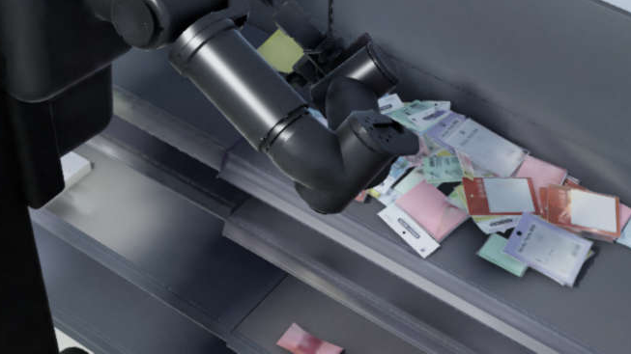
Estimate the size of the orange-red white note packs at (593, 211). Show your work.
Physical size ≈ 13.1 cm
Opposite edges: (547, 202), (620, 217)
Size in the image = sqrt((620 - 547)^2 + (217 - 202)^2) = 75 px
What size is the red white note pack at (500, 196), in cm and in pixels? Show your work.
Physical size ≈ 12.7 cm
Opposite edges: (465, 196), (537, 196)
Size in the image = 537 - 465 = 72 px
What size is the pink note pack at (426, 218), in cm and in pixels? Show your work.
Physical size ≈ 10.7 cm
Opposite edges: (402, 193), (445, 237)
Size in the image = sqrt((445 - 402)^2 + (237 - 193)^2) = 62 px
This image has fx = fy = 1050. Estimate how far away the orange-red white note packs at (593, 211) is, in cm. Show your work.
Depth = focal length * physical size / size in the image = 1050 * 13.1 / 75 = 183.4 cm
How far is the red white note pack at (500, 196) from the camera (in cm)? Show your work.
Depth = focal length * physical size / size in the image = 1050 * 12.7 / 72 = 185.2 cm
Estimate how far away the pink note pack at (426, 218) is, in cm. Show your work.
Depth = focal length * physical size / size in the image = 1050 * 10.7 / 62 = 181.2 cm
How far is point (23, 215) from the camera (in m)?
1.491
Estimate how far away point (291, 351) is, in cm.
214.0
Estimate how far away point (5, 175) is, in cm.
142.3
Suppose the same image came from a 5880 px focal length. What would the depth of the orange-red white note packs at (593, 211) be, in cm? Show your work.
Depth = focal length * physical size / size in the image = 5880 * 13.1 / 75 = 1027.0 cm
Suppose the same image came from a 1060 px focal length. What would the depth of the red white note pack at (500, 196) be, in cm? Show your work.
Depth = focal length * physical size / size in the image = 1060 * 12.7 / 72 = 187.0 cm
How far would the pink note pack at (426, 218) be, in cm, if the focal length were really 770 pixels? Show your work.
Depth = focal length * physical size / size in the image = 770 * 10.7 / 62 = 132.9 cm
